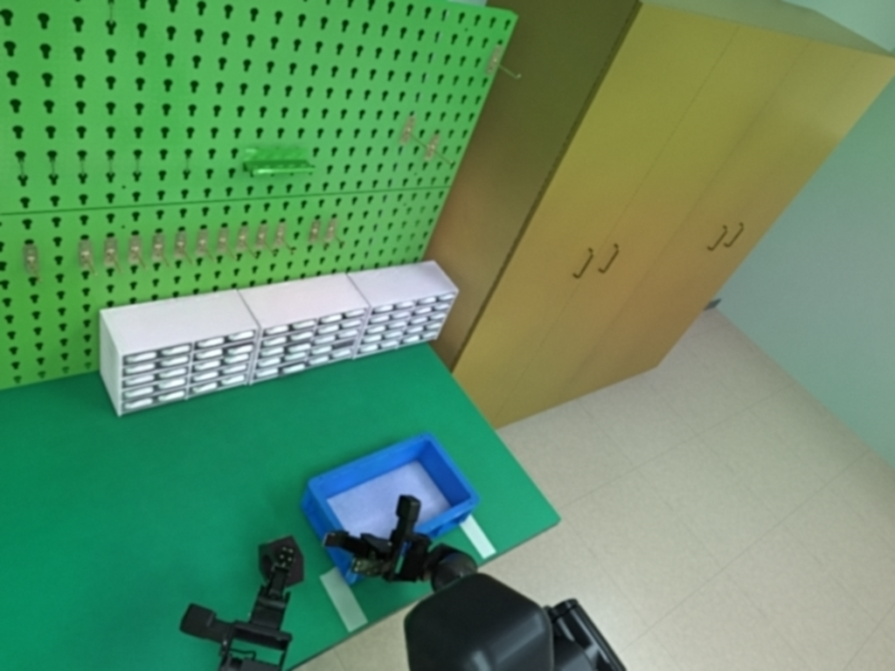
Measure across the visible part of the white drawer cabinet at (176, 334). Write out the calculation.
True span ~ 26.1 cm
Edge pixels: (171, 298), (187, 398)
Span in the image = sqrt((187 - 171)**2 + (398 - 298)**2) = 101 px
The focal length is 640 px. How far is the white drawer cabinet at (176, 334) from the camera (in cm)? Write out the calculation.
Depth = focal length * true span / span in the image = 640 * 26.1 / 101 = 165.4 cm
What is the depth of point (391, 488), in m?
1.68
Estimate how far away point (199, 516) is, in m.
1.46
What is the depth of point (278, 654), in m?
1.31
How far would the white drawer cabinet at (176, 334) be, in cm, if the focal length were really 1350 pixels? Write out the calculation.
Depth = focal length * true span / span in the image = 1350 * 26.1 / 101 = 348.9 cm
